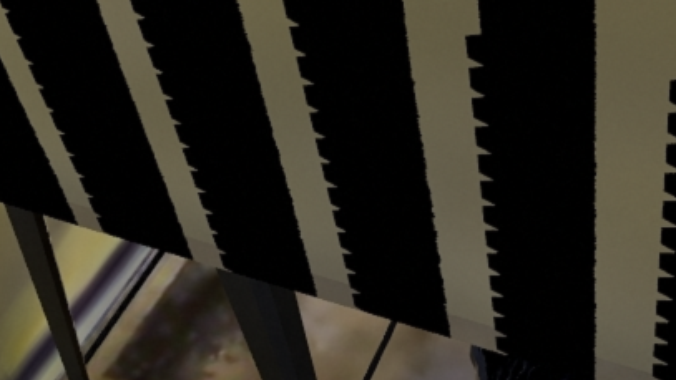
point column 411, row 336 camera distance (cm)	180
estimated 3D distance, point column 220, row 14 to point column 39, row 218 (cm)	72
lens-to-point column 334, row 279 distance (cm)	84
distance camera to point column 127, row 370 (cm)	184
measured depth of point column 269, row 332 (cm)	127
point column 372, row 199-point column 39, row 218 closer to camera	point column 372, row 199
distance from camera to point column 220, row 14 (cm)	66
spatial distance point column 269, row 332 to point column 411, row 336 (cm)	56
